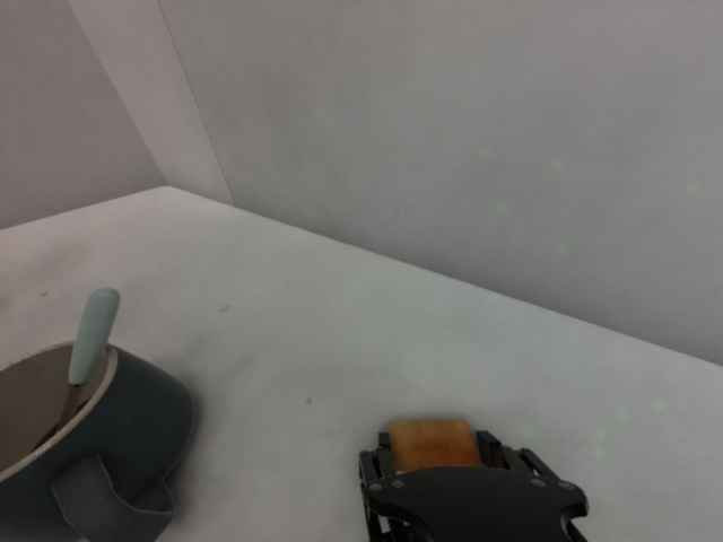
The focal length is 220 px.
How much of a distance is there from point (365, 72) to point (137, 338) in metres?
0.37

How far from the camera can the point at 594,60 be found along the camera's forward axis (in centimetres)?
15.8

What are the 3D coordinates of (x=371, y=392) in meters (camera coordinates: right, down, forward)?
(0.008, 0.107, 0.195)

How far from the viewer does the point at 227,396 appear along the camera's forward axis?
0.19 metres

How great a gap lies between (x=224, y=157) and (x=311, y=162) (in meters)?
0.22

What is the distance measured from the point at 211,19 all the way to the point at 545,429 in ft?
1.87

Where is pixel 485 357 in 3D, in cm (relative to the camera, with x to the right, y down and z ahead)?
(12.3, 8.6, 22.0)

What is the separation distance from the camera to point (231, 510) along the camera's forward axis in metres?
0.14

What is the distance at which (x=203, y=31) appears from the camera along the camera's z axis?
0.30 meters

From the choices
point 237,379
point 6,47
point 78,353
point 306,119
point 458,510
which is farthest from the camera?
point 6,47

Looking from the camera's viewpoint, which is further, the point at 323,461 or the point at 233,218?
the point at 233,218

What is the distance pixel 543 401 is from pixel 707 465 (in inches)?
3.89

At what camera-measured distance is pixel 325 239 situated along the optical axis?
0.39 meters

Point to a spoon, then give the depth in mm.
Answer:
(84, 348), 122 mm

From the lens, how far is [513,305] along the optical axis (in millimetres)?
272

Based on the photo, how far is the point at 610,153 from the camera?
178 mm

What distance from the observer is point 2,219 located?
416 mm

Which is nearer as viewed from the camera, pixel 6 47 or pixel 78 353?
pixel 78 353
